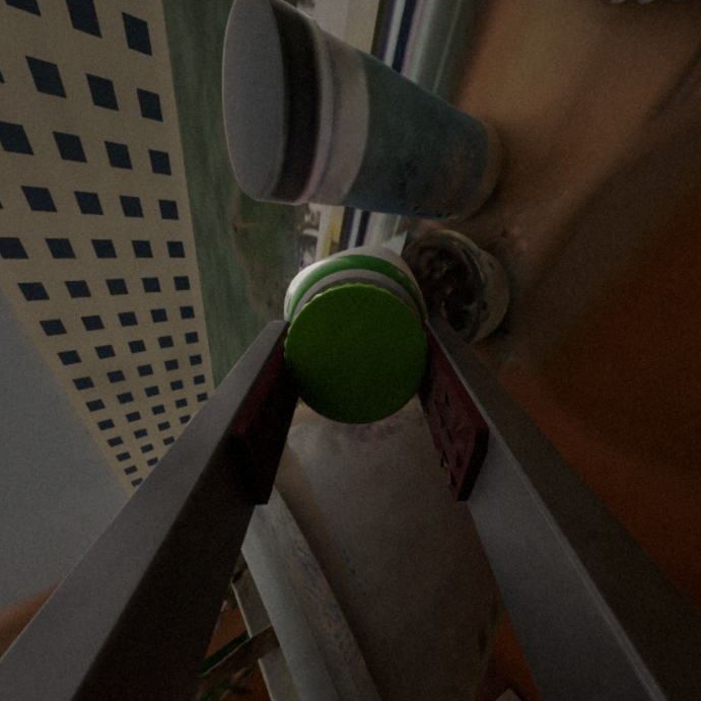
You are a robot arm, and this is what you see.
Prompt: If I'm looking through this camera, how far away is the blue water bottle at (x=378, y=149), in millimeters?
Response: It's about 121 millimeters away.

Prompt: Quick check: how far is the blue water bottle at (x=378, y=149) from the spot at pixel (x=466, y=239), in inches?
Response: 2.8 inches

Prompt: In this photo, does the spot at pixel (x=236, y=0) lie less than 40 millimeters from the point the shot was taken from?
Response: no

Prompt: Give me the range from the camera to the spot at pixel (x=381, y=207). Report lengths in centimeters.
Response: The depth is 15.3 centimeters.

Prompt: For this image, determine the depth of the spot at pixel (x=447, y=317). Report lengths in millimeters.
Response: The camera is 168 millimeters from the spot at pixel (x=447, y=317).

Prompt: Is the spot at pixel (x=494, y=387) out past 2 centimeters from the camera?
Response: yes

